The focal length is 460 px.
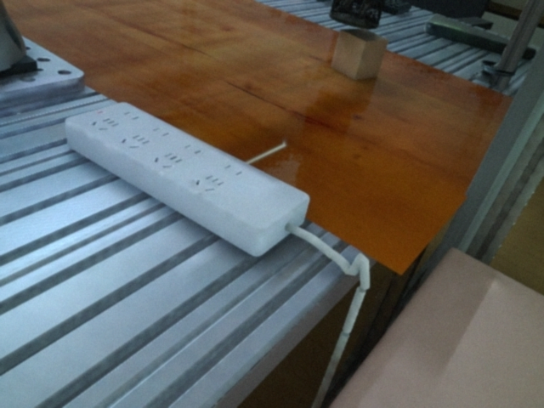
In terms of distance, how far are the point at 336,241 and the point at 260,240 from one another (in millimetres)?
80

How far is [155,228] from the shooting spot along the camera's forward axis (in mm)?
394

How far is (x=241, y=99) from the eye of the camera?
2.027 ft

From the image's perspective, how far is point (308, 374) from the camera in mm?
1166

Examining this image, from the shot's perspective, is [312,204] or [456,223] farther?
[456,223]

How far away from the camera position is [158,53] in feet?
2.294

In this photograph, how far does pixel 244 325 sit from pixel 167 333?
0.053 metres

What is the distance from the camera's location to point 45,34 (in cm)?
68.3

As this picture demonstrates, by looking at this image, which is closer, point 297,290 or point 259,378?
point 259,378

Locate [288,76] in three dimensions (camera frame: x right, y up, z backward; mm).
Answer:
(26, 200, -720)

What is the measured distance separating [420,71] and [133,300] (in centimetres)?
73.0

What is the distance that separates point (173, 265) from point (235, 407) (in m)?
0.117

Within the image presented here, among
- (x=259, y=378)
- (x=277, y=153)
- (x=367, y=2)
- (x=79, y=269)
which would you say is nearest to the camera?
(x=259, y=378)

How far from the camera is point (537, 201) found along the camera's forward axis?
6.940ft

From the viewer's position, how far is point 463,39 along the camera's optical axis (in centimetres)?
109.7

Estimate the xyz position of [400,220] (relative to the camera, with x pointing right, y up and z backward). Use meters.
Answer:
(0.126, -0.016, -0.449)

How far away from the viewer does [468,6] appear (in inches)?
72.76
